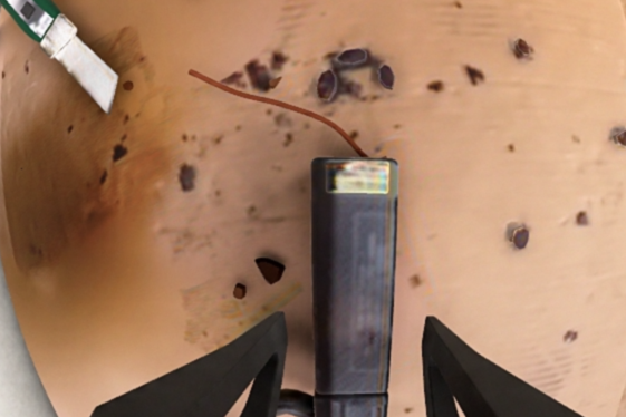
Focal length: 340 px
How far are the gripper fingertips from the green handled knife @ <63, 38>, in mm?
214 mm

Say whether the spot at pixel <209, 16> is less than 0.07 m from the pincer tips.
no

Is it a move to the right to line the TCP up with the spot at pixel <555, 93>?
yes

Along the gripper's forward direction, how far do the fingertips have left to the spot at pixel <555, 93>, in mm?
52 mm

